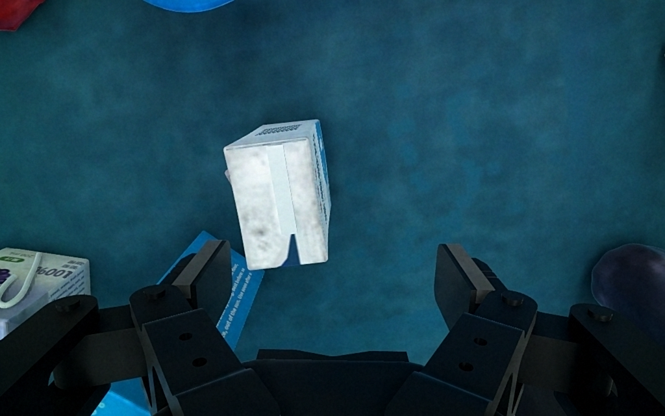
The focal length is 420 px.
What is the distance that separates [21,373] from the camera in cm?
7.8

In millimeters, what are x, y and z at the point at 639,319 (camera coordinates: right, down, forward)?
(195, 71, 271)

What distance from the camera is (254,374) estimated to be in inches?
2.65

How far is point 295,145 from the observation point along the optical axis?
7.85 inches

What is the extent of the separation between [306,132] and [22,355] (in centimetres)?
15.7

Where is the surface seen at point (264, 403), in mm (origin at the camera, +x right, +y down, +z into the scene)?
(-10, 28, 61)

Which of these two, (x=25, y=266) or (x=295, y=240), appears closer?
(x=295, y=240)

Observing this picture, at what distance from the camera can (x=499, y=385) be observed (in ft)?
0.228

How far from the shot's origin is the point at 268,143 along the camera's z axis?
198 millimetres

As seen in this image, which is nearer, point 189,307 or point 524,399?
point 189,307

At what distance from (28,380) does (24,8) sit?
0.287 metres

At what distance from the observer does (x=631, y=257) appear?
0.975 feet

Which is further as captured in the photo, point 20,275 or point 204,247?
point 20,275

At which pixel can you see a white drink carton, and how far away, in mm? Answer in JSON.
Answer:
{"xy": [282, 171], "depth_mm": 200}

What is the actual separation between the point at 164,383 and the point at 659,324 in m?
0.290

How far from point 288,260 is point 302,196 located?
0.035 m

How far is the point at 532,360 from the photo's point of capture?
10.3 cm

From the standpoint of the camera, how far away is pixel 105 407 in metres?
0.171
